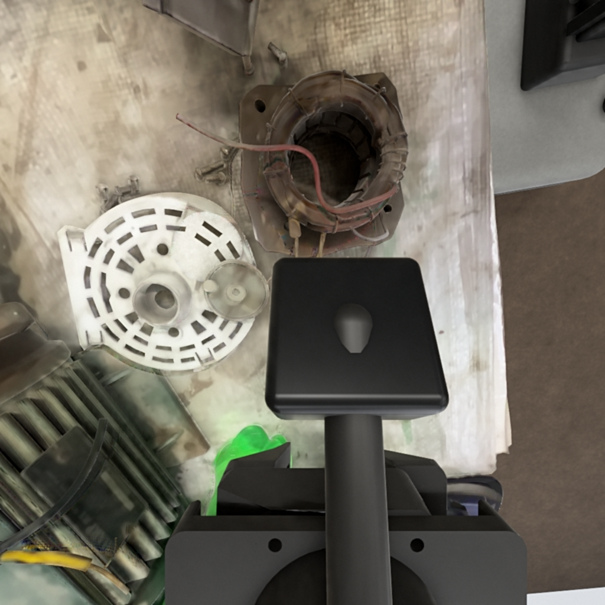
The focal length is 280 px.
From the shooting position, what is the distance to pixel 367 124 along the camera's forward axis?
0.139 metres

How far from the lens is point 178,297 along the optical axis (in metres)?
0.186

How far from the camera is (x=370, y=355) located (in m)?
0.065

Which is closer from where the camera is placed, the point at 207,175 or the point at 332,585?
the point at 332,585

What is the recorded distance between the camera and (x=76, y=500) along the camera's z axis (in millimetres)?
153

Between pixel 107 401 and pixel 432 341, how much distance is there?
0.728 feet

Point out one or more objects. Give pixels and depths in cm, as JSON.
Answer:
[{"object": "brown stator core", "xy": [266, 140], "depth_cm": 13.3}, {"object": "white slotted disk", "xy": [185, 260], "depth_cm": 19.3}, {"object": "translucent plastic disc", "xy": [225, 299], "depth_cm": 19.8}]

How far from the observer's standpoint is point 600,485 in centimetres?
101.8

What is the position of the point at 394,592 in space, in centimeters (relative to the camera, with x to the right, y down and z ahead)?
(2.2, 7.0, 6.8)

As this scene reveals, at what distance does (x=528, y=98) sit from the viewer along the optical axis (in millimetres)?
482

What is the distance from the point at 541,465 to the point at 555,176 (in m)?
0.998

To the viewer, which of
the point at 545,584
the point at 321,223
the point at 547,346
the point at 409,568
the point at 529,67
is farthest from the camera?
the point at 545,584

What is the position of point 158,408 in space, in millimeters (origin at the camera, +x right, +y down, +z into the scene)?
(-124, 91, 243)

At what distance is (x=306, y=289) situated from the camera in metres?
0.073

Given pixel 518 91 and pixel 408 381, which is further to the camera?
pixel 518 91

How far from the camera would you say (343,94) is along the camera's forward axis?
121 mm

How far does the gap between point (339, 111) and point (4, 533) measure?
10.21 inches

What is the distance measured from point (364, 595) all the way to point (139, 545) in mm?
196
